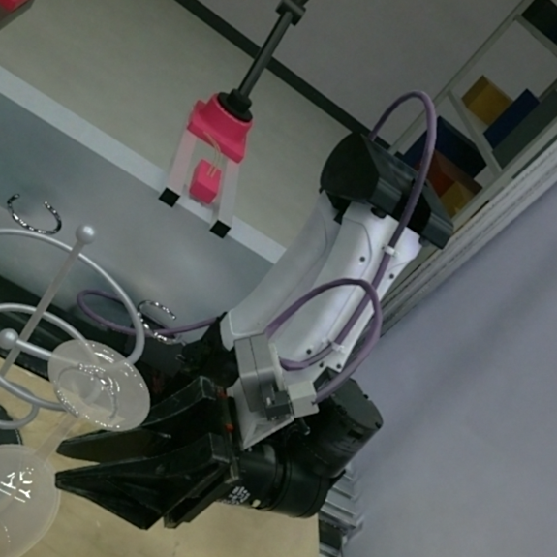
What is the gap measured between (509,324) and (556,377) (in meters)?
0.123

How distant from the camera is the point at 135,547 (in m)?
0.648

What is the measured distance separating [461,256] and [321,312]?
0.474 metres

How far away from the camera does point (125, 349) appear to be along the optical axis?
823 mm

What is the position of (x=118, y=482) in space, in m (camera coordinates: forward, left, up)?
(0.465, 0.115, -0.147)

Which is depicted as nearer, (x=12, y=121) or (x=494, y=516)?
(x=494, y=516)

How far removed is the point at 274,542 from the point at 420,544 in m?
0.172

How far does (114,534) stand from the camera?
64.5cm

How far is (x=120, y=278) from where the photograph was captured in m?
0.924

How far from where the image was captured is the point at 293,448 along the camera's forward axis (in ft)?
1.672

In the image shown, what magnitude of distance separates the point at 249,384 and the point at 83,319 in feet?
1.462

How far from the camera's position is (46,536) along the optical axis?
599 mm

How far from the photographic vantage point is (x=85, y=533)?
24.63 inches

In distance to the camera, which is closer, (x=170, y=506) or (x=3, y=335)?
(x=3, y=335)

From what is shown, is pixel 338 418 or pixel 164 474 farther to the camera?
pixel 338 418

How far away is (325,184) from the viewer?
63.9 cm

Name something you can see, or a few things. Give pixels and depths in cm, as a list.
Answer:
- clear wine glass (103, 388): 41.6 cm

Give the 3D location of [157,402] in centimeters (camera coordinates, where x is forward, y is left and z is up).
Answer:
(78.6, 14.7, -15.0)
